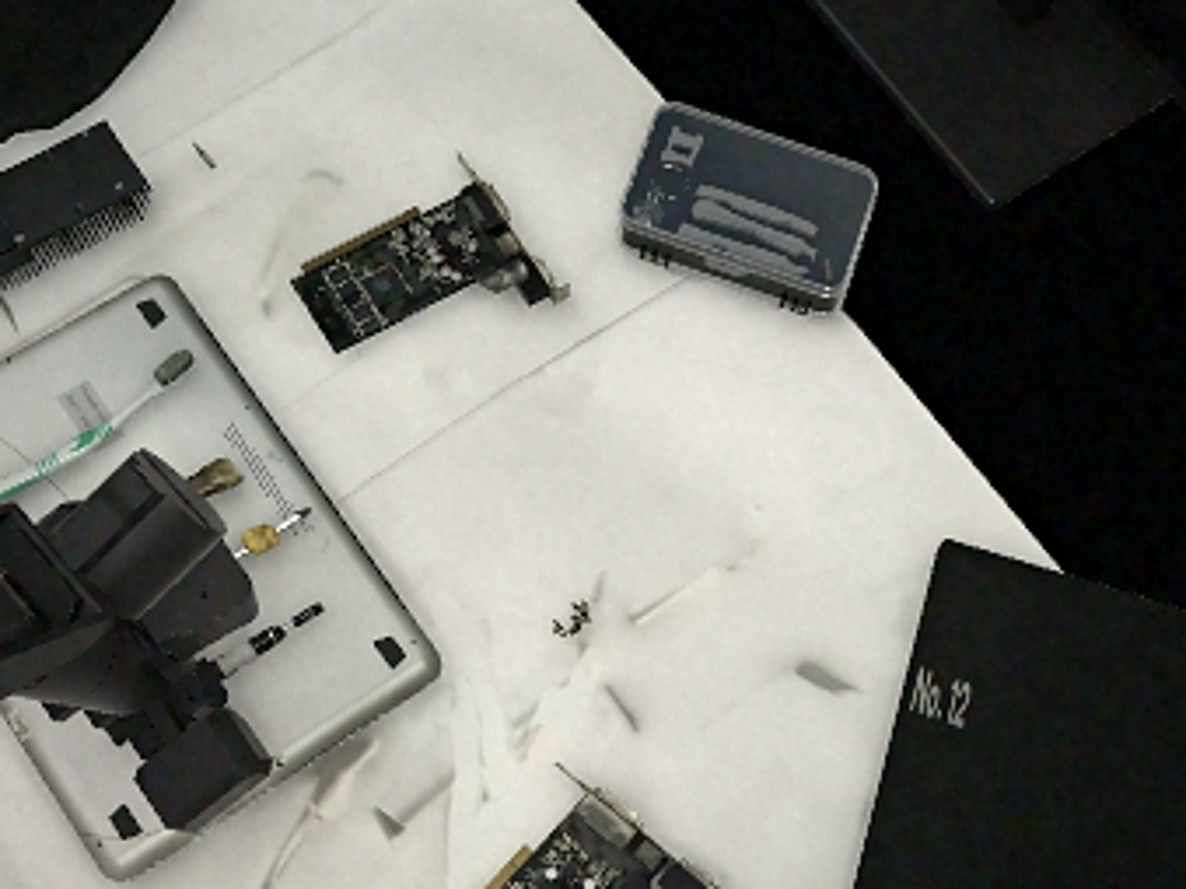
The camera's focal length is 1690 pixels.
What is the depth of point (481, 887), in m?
0.995
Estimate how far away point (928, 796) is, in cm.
101.6
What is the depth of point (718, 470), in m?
1.089
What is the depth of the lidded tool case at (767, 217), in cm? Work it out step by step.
True span ≈ 15.9 cm
Edge pixels: (630, 171), (860, 249)
Span in pixels = sqrt((860 - 630)^2 + (249 - 171)^2) = 243 px
Distance from the camera = focal length * true span / span in pixels = 1690 * 15.9 / 243 = 110.6 cm
